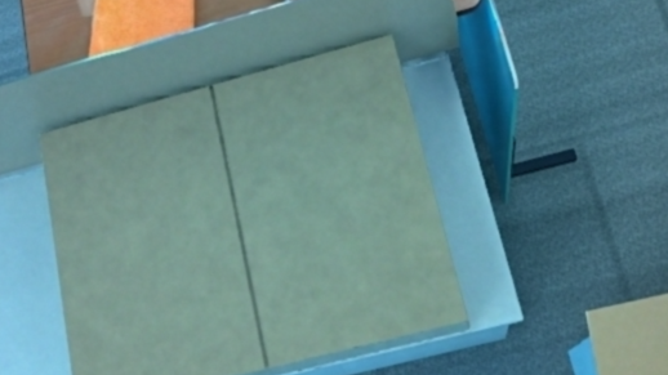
### Say the depth of the spot at (430, 233). Measure in inches.
Close to 43.1 inches.

### distance camera the shipping box at (230, 278)
Measure in inches.
About 44.2 inches.

### Going by depth from the camera, is the spot at (206, 356) the nearer one relative to the spot at (517, 366)? Write 1 for yes and 0 for no.
1

### Tell me how far into the scene the spot at (619, 160) sits, measured from the camera. Measure in inches.
It's about 70.8 inches away.

### From where this photo was taken, how far away is the spot at (120, 272) in inches?
Close to 45.2 inches.

### What's the distance to the spot at (8, 89) from the camera position in inches?
I'd say 42.7 inches.

### Estimate the camera's range to the spot at (38, 134). Measure in inches.
That's 48.7 inches.

